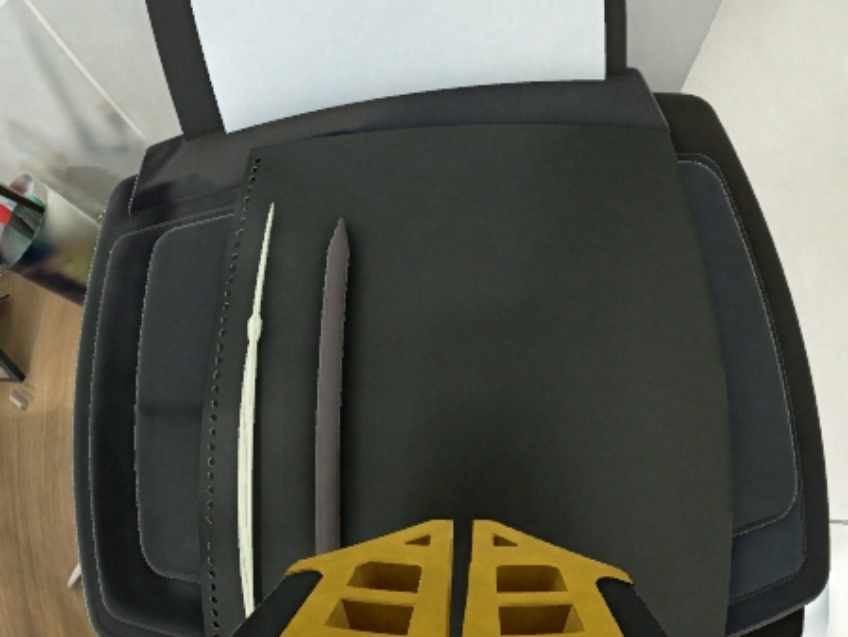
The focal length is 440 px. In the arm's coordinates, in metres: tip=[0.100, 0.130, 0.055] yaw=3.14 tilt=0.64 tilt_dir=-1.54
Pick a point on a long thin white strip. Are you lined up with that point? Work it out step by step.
Long thin white strip: pixel (244, 445)
Going straight down, the gripper lands at: (469, 503)
Error right in the picture: about -0.085 m
Error up in the picture: about 0.014 m
Picture right, in the arm's axes = (cos(yaw), sin(yaw)) = (cos(3.14), sin(3.14)) = (-1.000, 0.002)
Picture up, in the arm's axes = (-sin(yaw), cos(yaw)) = (-0.002, -1.000)
Move = error right * picture right + error up * picture up = -0.085 * (-1.000, 0.002) + 0.014 * (-0.002, -1.000) = (0.085, -0.014) m
Goal = tip + move = (0.100, 0.130) + (0.085, -0.014) = (0.185, 0.116) m
Length of the move = sqrt(0.085^2 + (-0.014)^2) = 0.086 m
Lined up (within 0.02 m)? 0.086 >= 0.02, so no
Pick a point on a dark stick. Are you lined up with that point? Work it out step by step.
Dark stick: pixel (323, 537)
Going straight down, the gripper lands at: (469, 503)
Error right in the picture: about -0.048 m
Error up in the picture: about -0.015 m
Picture right, in the arm's axes = (cos(yaw), sin(yaw)) = (cos(3.14), sin(3.14)) = (-1.000, 0.002)
Picture up, in the arm's axes = (-sin(yaw), cos(yaw)) = (-0.002, -1.000)
Move = error right * picture right + error up * picture up = -0.048 * (-1.000, 0.002) + (-0.015) * (-0.002, -1.000) = (0.048, 0.015) m
Goal = tip + move = (0.100, 0.130) + (0.048, 0.015) = (0.148, 0.145) m
Length of the move = sqrt(0.048^2 + 0.015^2) = 0.050 m
Lined up (within 0.02 m)? 0.050 >= 0.02, so no
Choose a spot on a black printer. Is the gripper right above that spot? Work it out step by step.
Black printer: pixel (144, 435)
Going straight down, the gripper lands at: (469, 503)
Error right in the picture: about -0.143 m
Error up in the picture: about 0.011 m
Picture right, in the arm's axes = (cos(yaw), sin(yaw)) = (cos(3.14), sin(3.14)) = (-1.000, 0.002)
Picture up, in the arm's axes = (-sin(yaw), cos(yaw)) = (-0.002, -1.000)
Move = error right * picture right + error up * picture up = -0.143 * (-1.000, 0.002) + 0.011 * (-0.002, -1.000) = (0.143, -0.011) m
Goal = tip + move = (0.100, 0.130) + (0.143, -0.011) = (0.243, 0.119) m
Length of the move = sqrt(0.143^2 + (-0.011)^2) = 0.143 m
Lined up (within 0.02 m)? 0.143 >= 0.02, so no
